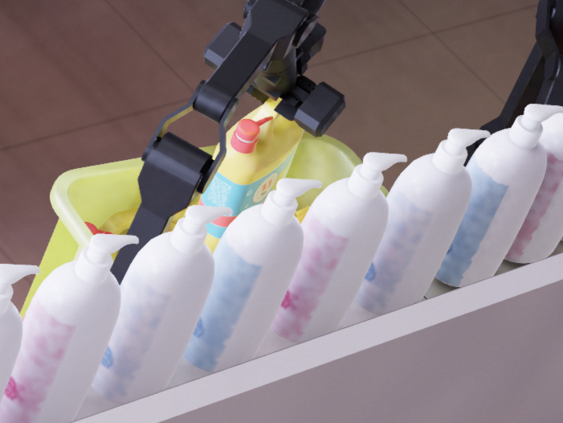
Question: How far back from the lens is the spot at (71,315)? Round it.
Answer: 341 centimeters

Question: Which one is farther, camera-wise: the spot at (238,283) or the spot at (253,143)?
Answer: the spot at (253,143)

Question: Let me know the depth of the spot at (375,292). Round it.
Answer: 384 centimeters

